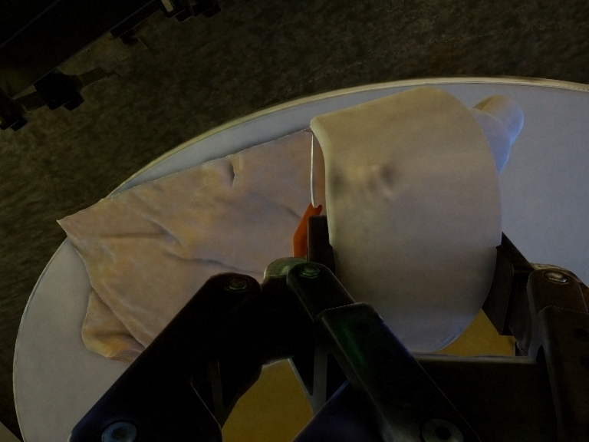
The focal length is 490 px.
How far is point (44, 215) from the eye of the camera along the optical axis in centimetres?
150.9

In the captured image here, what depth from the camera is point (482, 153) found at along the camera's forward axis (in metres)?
0.145

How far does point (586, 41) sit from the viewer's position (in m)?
1.093

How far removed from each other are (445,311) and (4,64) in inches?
21.42

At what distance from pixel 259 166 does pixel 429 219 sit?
1.366 feet

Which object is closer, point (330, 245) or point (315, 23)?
point (330, 245)

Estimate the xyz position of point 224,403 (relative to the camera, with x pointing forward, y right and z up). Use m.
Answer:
(0.112, -0.016, -0.042)

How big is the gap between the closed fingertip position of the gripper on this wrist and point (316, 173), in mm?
50

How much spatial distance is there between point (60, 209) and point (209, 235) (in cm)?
108.7

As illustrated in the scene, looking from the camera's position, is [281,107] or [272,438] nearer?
[281,107]

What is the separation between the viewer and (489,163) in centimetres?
14.4

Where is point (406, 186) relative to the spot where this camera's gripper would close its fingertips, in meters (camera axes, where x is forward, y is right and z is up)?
(-0.032, -0.003, 0.016)

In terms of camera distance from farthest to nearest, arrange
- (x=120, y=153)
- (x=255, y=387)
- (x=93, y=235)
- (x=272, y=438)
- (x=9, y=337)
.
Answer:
(x=9, y=337)
(x=120, y=153)
(x=255, y=387)
(x=93, y=235)
(x=272, y=438)

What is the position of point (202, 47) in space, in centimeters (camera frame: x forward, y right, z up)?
(120.4, -22.7, 42.4)

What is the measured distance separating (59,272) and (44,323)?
0.350 feet

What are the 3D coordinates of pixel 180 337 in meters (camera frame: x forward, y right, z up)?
(0.098, -0.023, -0.023)

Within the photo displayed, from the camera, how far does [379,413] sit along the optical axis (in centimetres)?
7.8

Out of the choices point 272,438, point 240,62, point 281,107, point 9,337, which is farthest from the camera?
point 9,337

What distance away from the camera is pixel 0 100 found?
19.67 inches

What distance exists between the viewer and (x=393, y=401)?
0.078 metres

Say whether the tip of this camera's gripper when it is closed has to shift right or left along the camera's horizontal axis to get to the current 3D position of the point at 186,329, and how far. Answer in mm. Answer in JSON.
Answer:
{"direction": "left", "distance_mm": 57}

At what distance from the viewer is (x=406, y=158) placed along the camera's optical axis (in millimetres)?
141

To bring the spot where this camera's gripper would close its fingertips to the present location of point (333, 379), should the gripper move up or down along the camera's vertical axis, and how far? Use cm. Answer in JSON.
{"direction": "down", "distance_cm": 2.7}

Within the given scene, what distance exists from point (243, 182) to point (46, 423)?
0.613 m

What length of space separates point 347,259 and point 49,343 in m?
0.740

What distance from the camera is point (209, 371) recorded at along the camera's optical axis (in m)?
0.099
